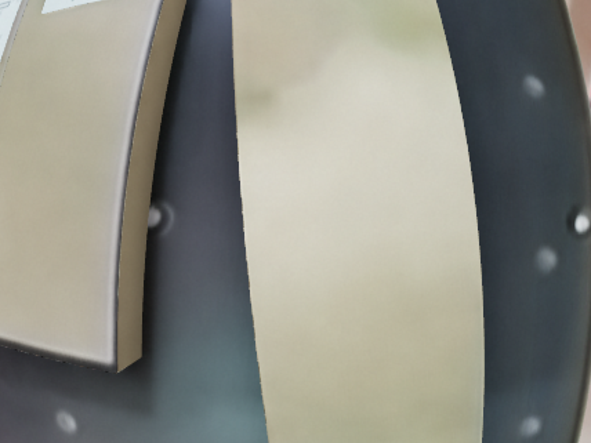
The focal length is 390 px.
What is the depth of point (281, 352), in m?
0.113
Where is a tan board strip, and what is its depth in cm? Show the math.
Location: (321, 135)
Opposite edges: (244, 230), (476, 209)
Span in the image = √((476 − 244)² + (230 − 209)²) = 233 px
Real span ≈ 7.1 cm
Distance = focal length × real span / span in the image = 390 × 7.1 / 233 = 11.9 cm
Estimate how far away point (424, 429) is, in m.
0.113
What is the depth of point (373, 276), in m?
0.113
